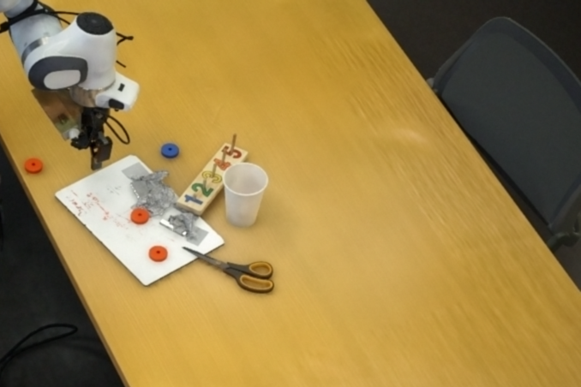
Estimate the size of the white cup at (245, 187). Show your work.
Physical span ≈ 13.0 cm
Edges: (245, 162), (245, 227)
Apparent span = 227 - 162 = 65 px
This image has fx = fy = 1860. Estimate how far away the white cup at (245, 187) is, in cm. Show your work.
Depth = focal length × physical span / apparent span = 1860 × 13.0 / 65 = 372.0 cm
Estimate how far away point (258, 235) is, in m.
3.68
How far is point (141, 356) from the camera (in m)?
3.47
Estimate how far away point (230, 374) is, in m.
3.45
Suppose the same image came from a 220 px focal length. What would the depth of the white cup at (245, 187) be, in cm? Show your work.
Depth = focal length × physical span / apparent span = 220 × 13.0 / 65 = 44.0 cm
